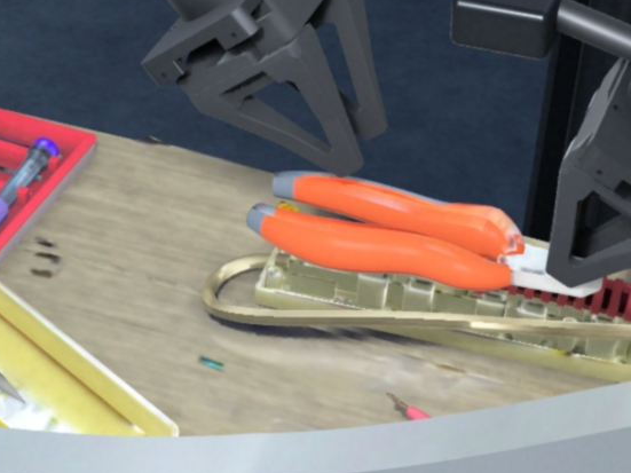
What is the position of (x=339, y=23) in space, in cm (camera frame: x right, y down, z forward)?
(1.1, -9.8, 87.3)

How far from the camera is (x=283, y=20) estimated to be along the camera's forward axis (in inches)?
32.39

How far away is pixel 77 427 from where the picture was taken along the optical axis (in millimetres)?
913

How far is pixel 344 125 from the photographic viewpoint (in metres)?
0.86

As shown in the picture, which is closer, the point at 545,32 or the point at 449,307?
the point at 545,32

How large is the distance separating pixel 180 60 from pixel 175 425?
17.2 centimetres

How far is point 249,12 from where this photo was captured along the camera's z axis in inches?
31.82

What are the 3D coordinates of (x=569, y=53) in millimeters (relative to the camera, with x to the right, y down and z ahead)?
(185, -133, 1387)

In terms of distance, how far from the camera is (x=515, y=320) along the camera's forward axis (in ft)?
3.06

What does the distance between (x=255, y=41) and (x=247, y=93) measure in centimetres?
3.4

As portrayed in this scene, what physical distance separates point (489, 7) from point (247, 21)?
105 mm

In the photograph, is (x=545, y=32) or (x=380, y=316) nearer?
(x=545, y=32)

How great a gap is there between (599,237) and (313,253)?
0.426ft

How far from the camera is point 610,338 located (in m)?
0.93

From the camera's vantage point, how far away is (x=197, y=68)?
852 millimetres

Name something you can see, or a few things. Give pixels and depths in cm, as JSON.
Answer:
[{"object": "orange cutting pliers", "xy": [448, 251], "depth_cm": 86.1}, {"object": "purple screwdriver", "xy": [38, 162], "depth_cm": 106.2}]

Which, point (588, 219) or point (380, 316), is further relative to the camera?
point (588, 219)

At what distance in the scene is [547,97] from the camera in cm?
143.5
